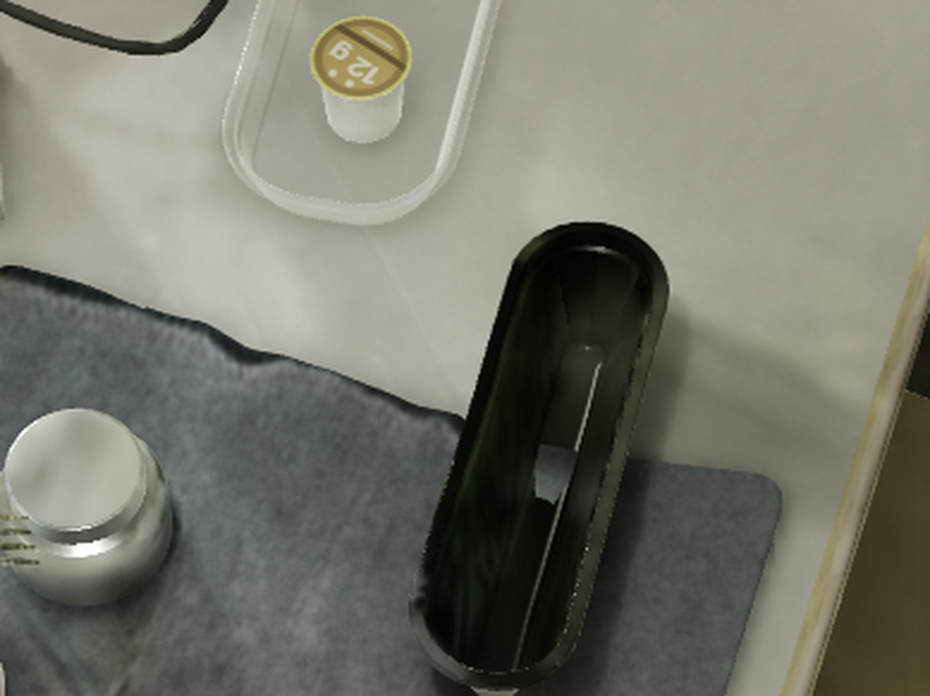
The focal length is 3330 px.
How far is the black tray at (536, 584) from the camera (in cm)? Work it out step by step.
Actual span ≈ 7.3 cm
Edges: (459, 437), (621, 480)
Span in pixels = √((621 - 459)² + (480 - 437)²) = 168 px
Depth = focal length · actual span / span in pixels = 3330 · 7.3 / 168 = 144.7 cm
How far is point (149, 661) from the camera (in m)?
1.487
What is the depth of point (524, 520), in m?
1.501
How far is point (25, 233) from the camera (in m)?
1.605
